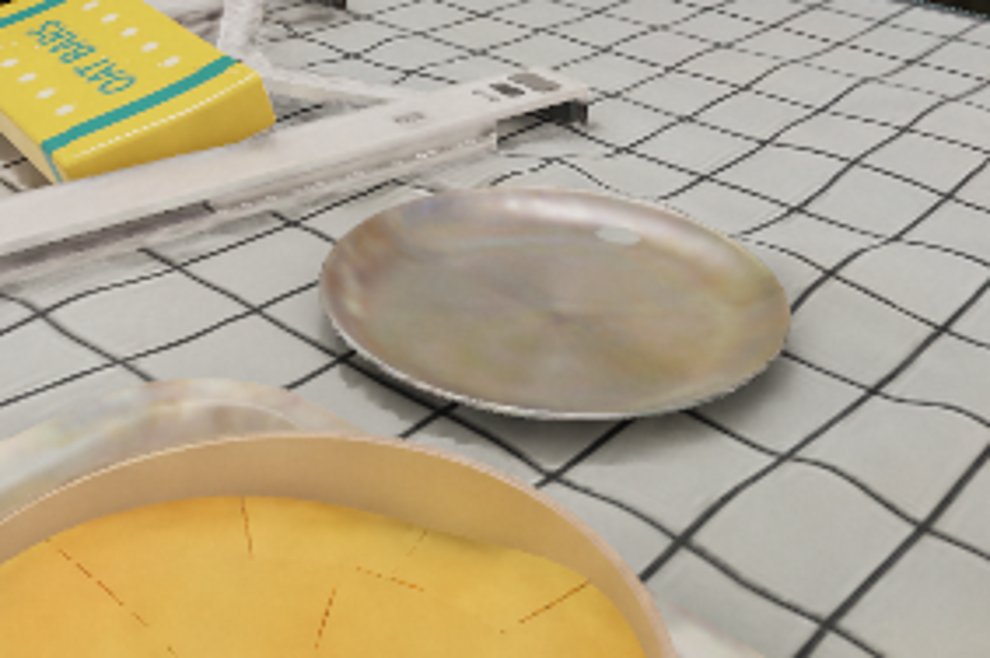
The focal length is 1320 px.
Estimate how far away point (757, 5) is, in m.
0.71
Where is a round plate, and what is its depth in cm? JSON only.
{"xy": [589, 320], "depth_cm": 39.2}
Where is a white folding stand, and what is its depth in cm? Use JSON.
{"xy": [92, 225], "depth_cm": 41.0}
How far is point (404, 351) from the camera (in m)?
0.37
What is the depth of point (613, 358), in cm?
37.3
